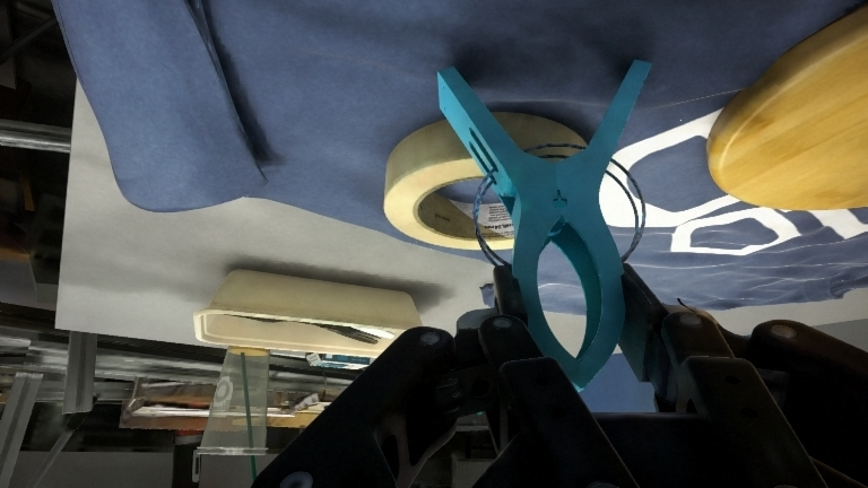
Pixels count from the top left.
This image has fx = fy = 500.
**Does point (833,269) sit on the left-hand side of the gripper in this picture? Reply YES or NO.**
NO

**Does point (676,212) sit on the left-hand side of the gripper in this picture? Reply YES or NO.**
NO

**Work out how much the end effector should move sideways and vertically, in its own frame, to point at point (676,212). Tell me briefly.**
You'd move 105 mm to the right and 19 mm down.

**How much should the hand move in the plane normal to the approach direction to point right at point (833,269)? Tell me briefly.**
You'd move 281 mm to the right and 92 mm down.

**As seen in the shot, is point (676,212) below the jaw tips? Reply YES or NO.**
NO.

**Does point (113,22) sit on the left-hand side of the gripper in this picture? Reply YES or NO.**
YES

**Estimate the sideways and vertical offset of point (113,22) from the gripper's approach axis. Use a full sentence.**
Move the gripper 157 mm to the left and 86 mm up.

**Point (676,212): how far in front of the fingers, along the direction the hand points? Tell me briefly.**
155 mm along the approach axis.

